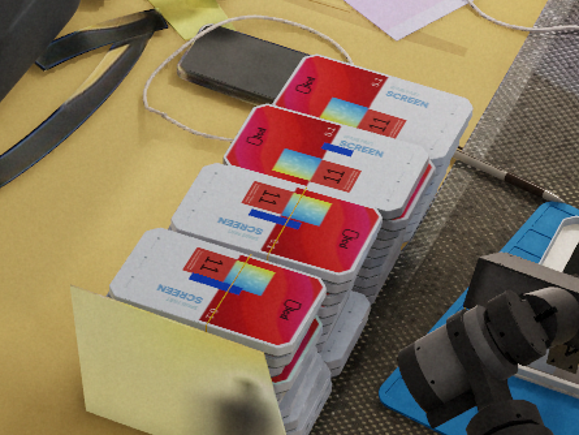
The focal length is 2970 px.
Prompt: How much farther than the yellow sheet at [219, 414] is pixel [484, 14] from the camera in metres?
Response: Approximately 0.46 meters.

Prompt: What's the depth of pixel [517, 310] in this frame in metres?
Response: It's 2.25 meters away.

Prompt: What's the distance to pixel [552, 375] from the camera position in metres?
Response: Somewhere near 2.56 meters.

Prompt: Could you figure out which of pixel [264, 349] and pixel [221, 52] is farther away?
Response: Pixel [221, 52], by depth.

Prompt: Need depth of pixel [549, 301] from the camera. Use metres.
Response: Somewhere near 2.30 meters.

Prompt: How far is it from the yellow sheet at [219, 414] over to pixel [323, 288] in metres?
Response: They're about 0.14 meters apart.

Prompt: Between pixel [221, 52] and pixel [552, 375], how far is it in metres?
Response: Best guess: 0.52 meters.

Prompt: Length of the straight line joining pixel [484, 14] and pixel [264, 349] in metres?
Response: Approximately 0.63 meters.

